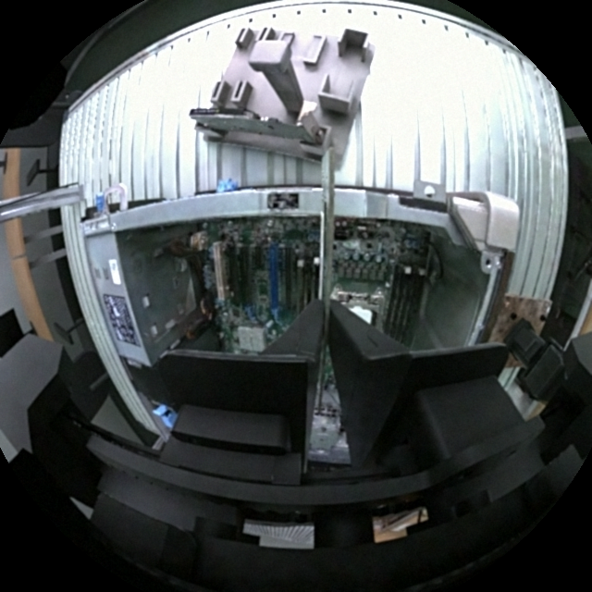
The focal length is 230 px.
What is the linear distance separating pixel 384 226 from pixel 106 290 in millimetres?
342

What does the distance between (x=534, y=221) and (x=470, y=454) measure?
1.440ft

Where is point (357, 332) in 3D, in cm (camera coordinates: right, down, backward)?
(1.9, 1.1, -7.0)

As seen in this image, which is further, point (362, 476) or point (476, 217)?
point (476, 217)

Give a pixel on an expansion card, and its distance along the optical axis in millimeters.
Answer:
[214,116], 187 millimeters

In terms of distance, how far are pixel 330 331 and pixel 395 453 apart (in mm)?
60

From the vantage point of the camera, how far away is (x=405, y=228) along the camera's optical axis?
25.5 centimetres

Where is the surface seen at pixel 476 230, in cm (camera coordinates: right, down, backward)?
(12.0, -4.3, -11.5)

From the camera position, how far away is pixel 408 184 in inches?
9.97

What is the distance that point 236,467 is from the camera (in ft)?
0.111

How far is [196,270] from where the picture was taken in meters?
0.318

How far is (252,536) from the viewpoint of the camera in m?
0.031

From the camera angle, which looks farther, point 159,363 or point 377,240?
point 377,240

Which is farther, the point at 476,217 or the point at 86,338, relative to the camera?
the point at 86,338

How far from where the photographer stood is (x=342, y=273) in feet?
0.943

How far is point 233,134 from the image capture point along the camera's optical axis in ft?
0.849

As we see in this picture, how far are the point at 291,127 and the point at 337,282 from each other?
0.650ft

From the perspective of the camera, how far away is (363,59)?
0.176 m
